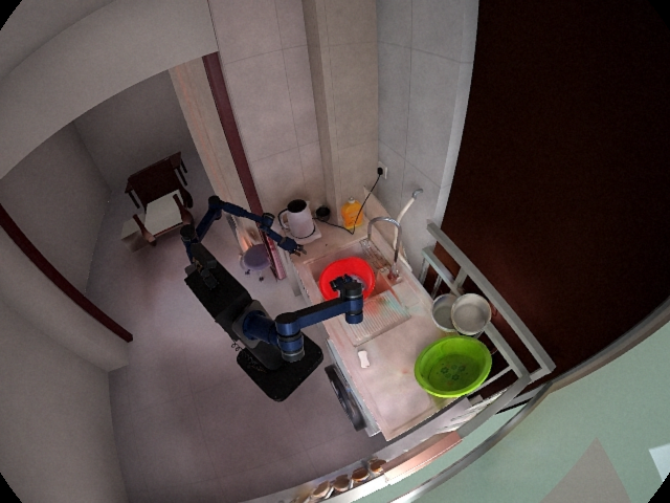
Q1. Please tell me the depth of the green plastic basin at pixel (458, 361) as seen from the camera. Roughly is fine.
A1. Approximately 1.2 meters

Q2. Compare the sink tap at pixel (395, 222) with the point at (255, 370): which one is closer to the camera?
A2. The sink tap at pixel (395, 222)

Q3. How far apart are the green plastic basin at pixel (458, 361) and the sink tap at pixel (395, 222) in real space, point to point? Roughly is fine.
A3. Approximately 0.8 meters

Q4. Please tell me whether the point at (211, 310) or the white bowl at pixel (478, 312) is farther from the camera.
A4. The white bowl at pixel (478, 312)

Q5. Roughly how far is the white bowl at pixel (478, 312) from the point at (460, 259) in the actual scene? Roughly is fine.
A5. Approximately 0.3 meters

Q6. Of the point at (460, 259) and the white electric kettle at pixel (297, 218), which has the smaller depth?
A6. The point at (460, 259)

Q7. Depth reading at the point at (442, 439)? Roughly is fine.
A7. Approximately 0.9 meters

